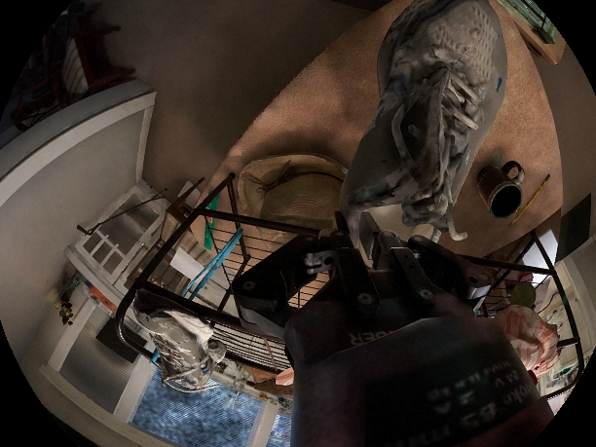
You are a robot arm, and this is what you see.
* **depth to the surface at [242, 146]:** 0.439 metres.
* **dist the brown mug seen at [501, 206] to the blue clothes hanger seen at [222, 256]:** 0.495 metres.
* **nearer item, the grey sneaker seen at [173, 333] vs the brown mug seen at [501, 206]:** The grey sneaker.
